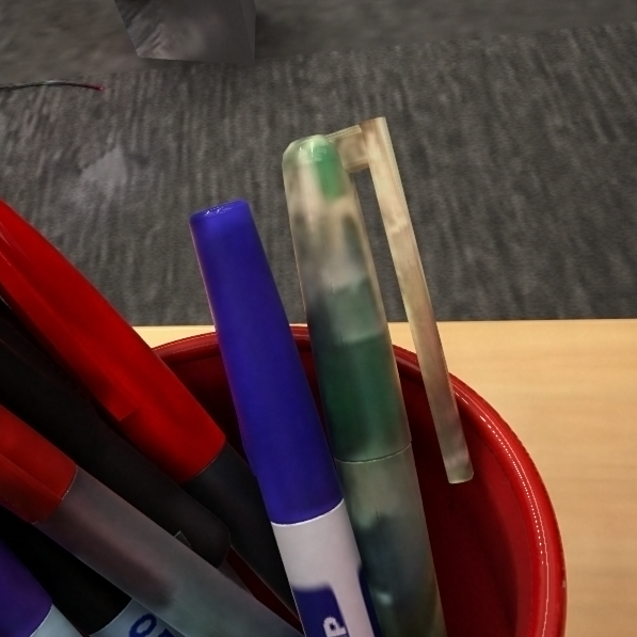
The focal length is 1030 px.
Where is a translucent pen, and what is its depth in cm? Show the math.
Pixel: (372, 507)
Opposite edges: (359, 553), (428, 539)
Apparent size = √((428 - 359)² + (553 - 539)²) = 70 px
Actual size ≈ 1.0 cm
Depth = focal length × actual size / apparent size = 1030 × 1.0 / 70 = 14.7 cm
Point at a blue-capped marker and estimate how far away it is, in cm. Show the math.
Pixel: (340, 580)
Opposite edges: (291, 588), (362, 567)
Apparent size = √((362 - 291)² + (588 - 567)²) = 74 px
Actual size ≈ 1.1 cm
Depth = focal length × actual size / apparent size = 1030 × 1.1 / 74 = 15.3 cm
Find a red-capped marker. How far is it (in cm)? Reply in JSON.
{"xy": [99, 510], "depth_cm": 13.9}
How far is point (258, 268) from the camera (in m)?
0.144
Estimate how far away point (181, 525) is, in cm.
15.3
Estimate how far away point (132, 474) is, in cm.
15.1
